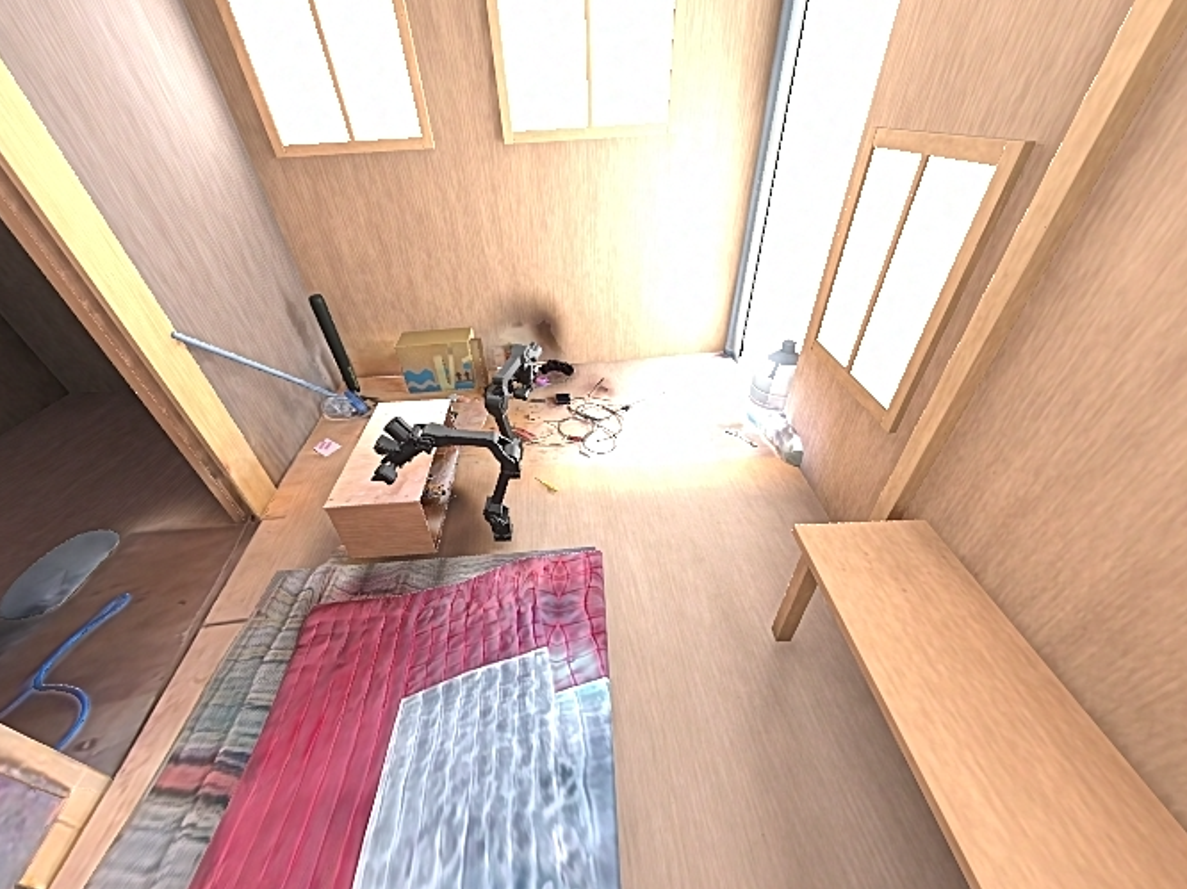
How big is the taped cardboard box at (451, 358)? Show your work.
Physical size ≈ 45.0 cm
Edge pixels: (399, 363), (484, 356)
Size in pixels = √((484 - 399)² + (363 - 356)²) = 85 px
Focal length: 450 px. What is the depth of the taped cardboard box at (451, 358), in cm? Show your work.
Distance from the camera = focal length × physical size / size in pixels = 450 × 45.0 / 85 = 238.2 cm
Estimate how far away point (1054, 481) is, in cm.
85.9
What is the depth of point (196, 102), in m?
1.692
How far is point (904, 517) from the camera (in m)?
1.276
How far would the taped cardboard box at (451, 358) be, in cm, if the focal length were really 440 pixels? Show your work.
Distance from the camera = focal length × physical size / size in pixels = 440 × 45.0 / 85 = 232.9 cm
